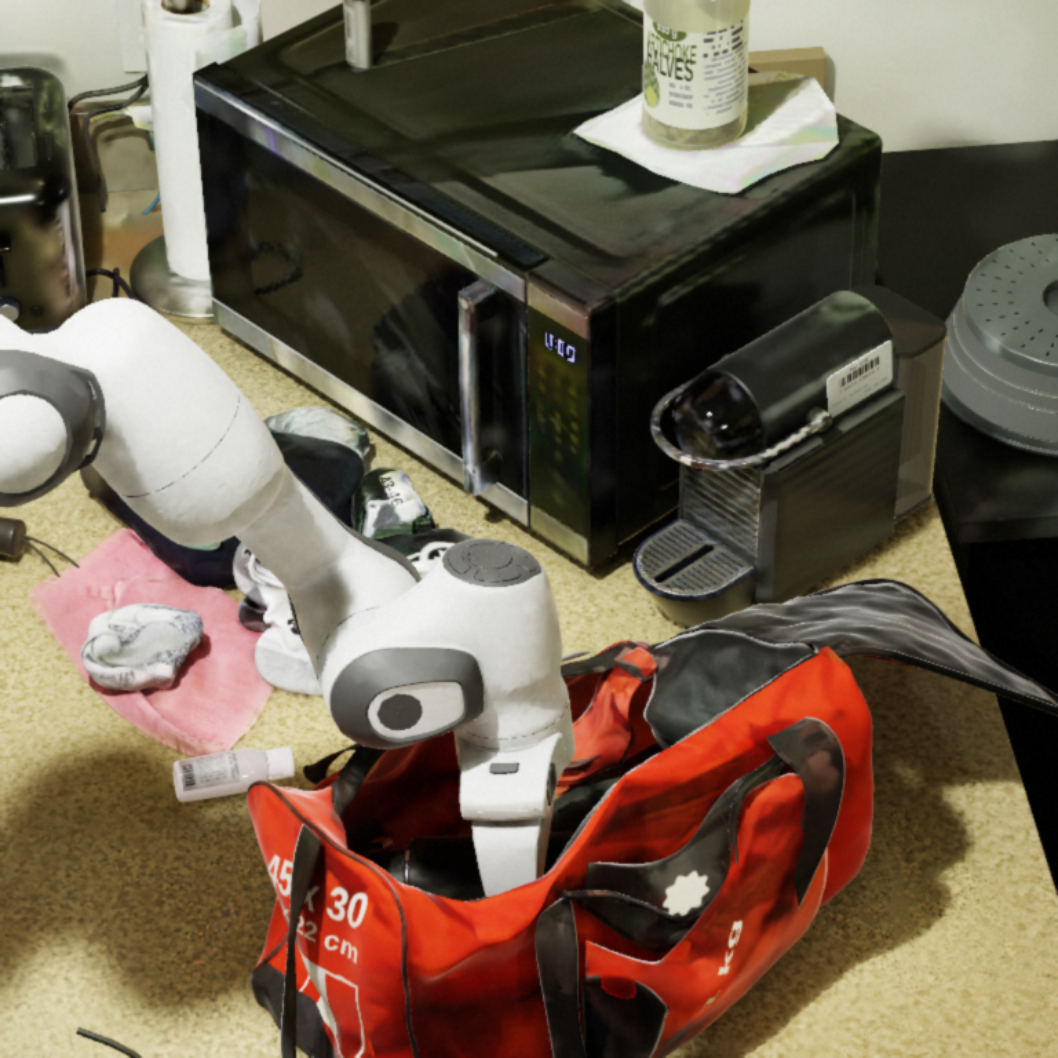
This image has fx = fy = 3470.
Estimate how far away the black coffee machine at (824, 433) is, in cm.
295.7
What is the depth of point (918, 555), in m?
3.019
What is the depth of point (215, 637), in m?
2.940
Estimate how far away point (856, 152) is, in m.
2.974
